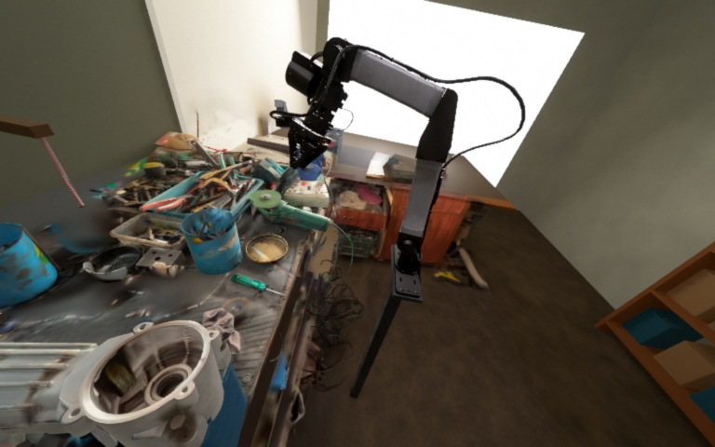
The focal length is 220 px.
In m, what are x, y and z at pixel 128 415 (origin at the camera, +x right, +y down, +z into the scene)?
(-0.170, 0.143, 0.164)

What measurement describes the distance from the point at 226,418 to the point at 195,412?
9.7 cm

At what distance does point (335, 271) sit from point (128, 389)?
1634 mm

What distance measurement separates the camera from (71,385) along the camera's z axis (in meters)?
0.176

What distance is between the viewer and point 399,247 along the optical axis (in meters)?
0.600

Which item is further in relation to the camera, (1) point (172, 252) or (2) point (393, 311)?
(2) point (393, 311)

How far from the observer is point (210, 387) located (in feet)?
0.716

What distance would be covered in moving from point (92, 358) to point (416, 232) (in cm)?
53.9

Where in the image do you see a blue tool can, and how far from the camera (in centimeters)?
[200,229], 57.0 centimeters

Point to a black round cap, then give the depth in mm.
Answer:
[107,266], 518 mm

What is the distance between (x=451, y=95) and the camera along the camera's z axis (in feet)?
1.253

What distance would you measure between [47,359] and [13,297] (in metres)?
0.468

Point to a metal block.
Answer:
(150, 262)

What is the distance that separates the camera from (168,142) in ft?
3.145

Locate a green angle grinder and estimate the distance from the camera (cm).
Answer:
(263, 199), 71.2 cm

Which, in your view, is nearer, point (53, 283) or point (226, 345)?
point (226, 345)

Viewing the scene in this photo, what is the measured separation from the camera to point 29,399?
17.2 cm

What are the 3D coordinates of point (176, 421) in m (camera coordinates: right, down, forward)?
(-0.150, 0.163, 0.182)

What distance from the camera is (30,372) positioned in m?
0.180

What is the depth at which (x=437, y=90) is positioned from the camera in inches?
15.67

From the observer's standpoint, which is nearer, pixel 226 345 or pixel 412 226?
pixel 226 345
